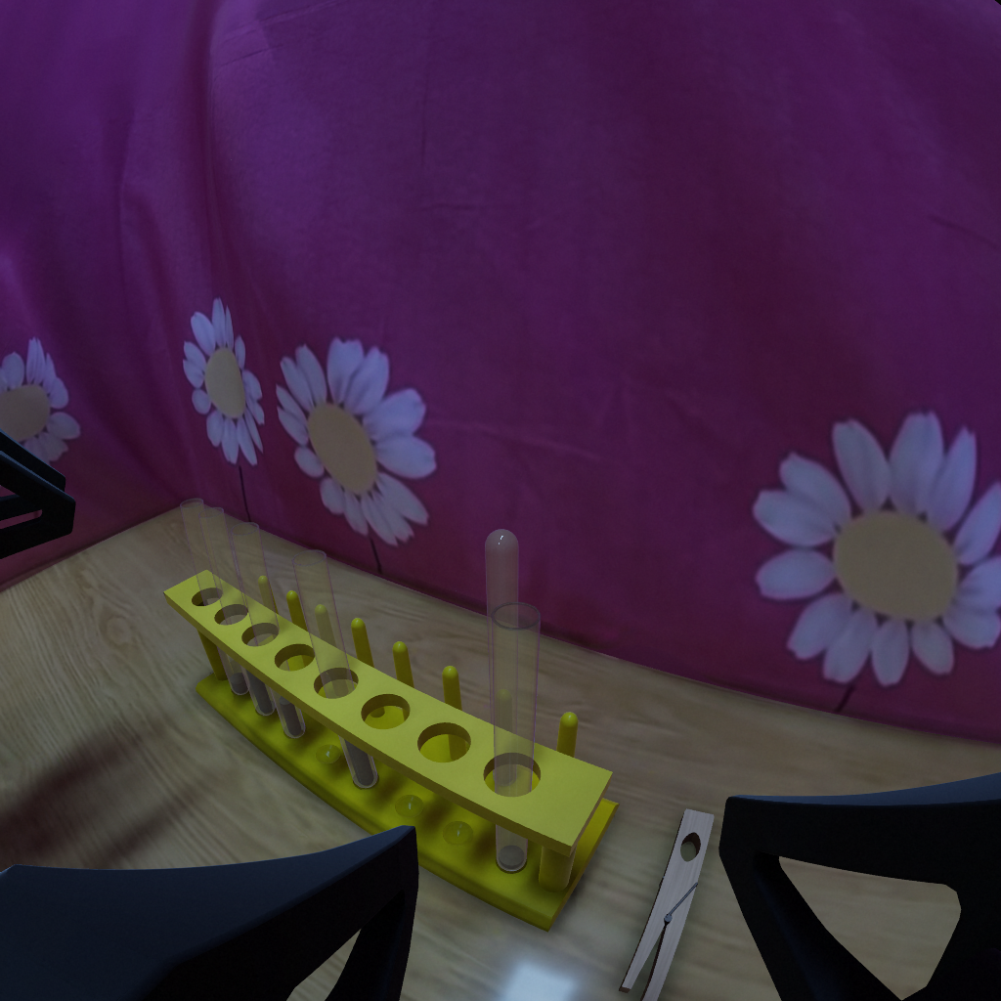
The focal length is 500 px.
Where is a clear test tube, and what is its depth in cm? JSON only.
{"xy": [518, 704], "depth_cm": 15.5}
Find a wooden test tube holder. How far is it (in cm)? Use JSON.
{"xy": [688, 873], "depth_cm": 18.6}
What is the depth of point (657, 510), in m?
0.319
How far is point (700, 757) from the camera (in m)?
0.268
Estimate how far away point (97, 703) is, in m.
0.282
